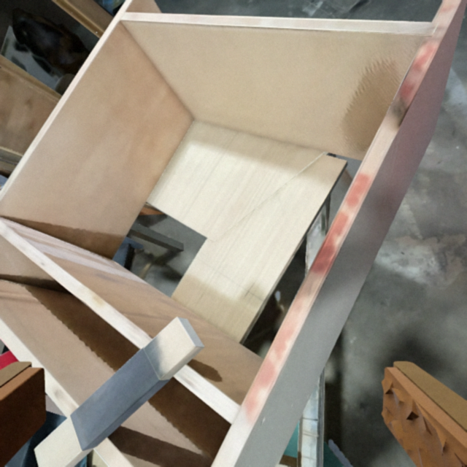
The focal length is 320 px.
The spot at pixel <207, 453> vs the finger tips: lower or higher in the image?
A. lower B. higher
A
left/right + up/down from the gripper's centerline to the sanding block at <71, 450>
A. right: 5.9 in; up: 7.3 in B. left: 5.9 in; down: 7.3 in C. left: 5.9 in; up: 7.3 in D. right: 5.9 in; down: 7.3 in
B
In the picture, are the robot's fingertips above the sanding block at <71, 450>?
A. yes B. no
A
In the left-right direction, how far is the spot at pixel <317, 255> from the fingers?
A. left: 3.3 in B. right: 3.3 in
B
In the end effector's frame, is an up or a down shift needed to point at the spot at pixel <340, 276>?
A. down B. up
A
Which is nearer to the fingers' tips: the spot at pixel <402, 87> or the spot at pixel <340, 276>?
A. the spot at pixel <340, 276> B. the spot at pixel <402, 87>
A
